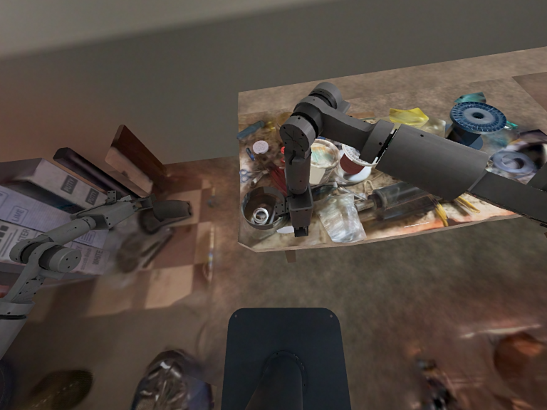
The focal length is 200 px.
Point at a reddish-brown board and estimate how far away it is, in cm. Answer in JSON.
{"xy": [127, 145], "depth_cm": 138.6}
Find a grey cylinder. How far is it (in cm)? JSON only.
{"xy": [399, 189], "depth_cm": 52.7}
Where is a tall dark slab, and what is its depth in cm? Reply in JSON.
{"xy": [90, 171], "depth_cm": 120.2}
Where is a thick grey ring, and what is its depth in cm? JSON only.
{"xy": [508, 172], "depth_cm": 56.3}
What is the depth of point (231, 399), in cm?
84.0
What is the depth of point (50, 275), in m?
0.37
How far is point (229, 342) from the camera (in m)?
0.93
